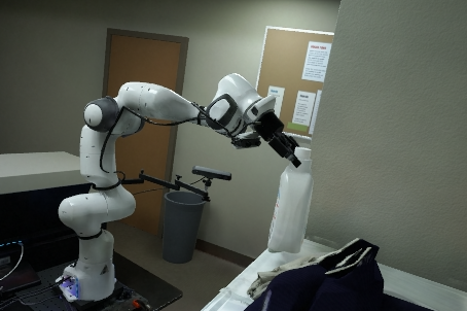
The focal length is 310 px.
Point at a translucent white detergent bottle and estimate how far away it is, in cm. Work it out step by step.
Location: (293, 234)
Edges: (283, 251), (301, 158)
Apparent size = √((301 - 283)² + (251 - 158)²) = 95 px
Physical size ≈ 26.5 cm
Depth = focal length × physical size / apparent size = 310 × 26.5 / 95 = 86.5 cm
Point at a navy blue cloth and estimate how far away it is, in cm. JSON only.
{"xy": [348, 294], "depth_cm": 64.5}
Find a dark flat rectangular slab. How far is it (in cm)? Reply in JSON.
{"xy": [29, 280], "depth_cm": 120.7}
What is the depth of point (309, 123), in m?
2.75
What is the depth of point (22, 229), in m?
1.32
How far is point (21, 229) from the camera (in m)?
1.32
